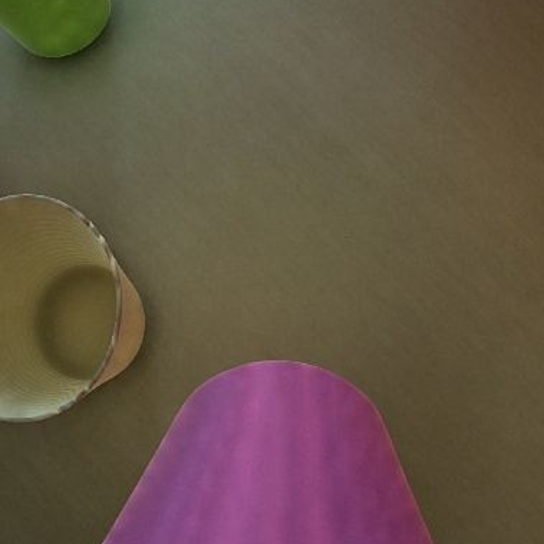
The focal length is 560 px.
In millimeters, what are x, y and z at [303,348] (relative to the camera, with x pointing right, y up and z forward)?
(15, -35, 258)

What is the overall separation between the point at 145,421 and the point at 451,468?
5.79 inches

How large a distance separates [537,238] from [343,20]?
156mm

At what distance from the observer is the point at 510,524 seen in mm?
243

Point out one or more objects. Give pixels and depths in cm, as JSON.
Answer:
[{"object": "cream plastic cup", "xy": [33, 332], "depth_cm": 24.8}]

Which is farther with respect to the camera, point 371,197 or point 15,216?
point 371,197

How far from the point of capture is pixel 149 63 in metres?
0.281

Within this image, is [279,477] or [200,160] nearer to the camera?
[279,477]

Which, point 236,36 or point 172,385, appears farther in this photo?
point 236,36

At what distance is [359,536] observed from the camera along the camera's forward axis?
0.242 ft

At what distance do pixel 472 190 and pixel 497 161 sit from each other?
0.023 meters

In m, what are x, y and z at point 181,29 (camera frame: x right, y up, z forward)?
(-0.050, 0.132, 0.284)

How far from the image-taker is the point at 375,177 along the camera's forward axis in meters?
0.270

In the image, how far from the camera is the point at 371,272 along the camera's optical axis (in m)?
0.263

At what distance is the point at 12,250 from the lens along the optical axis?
21.2 centimetres

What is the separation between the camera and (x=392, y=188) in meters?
0.269

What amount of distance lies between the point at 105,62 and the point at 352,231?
161mm

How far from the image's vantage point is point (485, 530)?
0.243 metres
